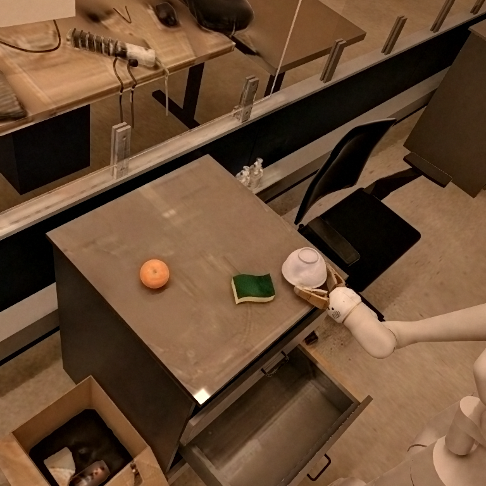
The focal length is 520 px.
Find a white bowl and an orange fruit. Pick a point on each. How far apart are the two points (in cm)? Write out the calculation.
White bowl: at (302, 273), depth ~ 141.2 cm
Orange fruit: at (149, 276), depth ~ 131.9 cm
Offset in the image plane ~ 39.9 cm
Depth offset = 141.2 - 131.9 = 9.3 cm
Distance = sqrt(offset in the image plane**2 + depth offset**2) = sqrt(39.9**2 + 9.3**2) = 41.0 cm
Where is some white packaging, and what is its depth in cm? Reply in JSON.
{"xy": [59, 464], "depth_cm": 159.9}
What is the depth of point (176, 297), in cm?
136.8
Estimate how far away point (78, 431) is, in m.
1.762
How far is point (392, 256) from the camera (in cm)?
218.1
